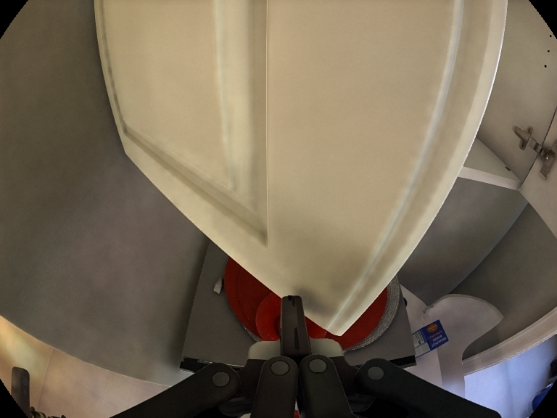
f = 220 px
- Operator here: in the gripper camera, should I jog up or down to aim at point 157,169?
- up
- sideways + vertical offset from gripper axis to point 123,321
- 26.1 centimetres to the left, then 18.2 centimetres down
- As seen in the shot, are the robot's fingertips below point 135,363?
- no
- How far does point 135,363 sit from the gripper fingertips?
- 39.9 centimetres
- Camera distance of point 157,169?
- 16.8 centimetres
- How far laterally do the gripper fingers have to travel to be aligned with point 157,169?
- 10.8 centimetres to the left
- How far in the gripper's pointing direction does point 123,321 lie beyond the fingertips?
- 12.0 centimetres
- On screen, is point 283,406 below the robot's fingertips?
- yes
